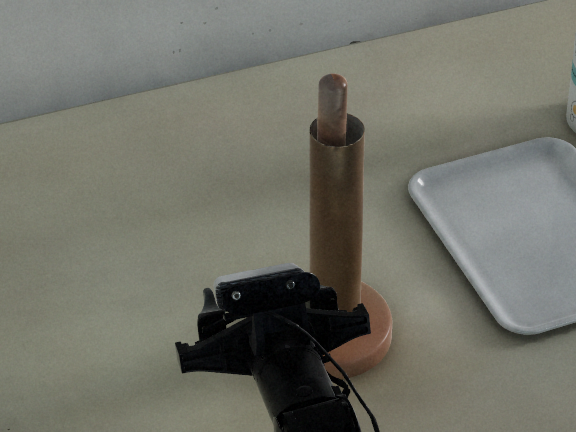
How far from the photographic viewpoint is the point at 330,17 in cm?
255.6

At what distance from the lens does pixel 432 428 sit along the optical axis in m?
2.157

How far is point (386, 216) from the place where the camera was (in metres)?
2.377

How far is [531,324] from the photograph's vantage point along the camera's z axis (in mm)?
2255

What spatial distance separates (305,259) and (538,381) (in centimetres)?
28.1

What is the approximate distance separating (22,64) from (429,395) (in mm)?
593

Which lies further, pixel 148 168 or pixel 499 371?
pixel 148 168

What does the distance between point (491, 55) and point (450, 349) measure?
0.472 metres

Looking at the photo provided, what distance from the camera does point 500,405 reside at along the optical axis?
2.179 meters

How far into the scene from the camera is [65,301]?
2279 millimetres

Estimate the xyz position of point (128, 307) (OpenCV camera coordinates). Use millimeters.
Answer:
(-159, 91, 2274)

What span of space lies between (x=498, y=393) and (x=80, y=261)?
1.480 ft

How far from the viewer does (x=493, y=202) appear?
7.837 feet

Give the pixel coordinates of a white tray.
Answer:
(557, 269)

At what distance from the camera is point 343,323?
192.7 cm

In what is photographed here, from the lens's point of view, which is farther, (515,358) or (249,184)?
(249,184)

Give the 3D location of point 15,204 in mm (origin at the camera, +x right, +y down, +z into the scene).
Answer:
(-285, -12, 2386)

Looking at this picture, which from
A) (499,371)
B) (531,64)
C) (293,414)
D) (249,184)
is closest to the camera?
(293,414)
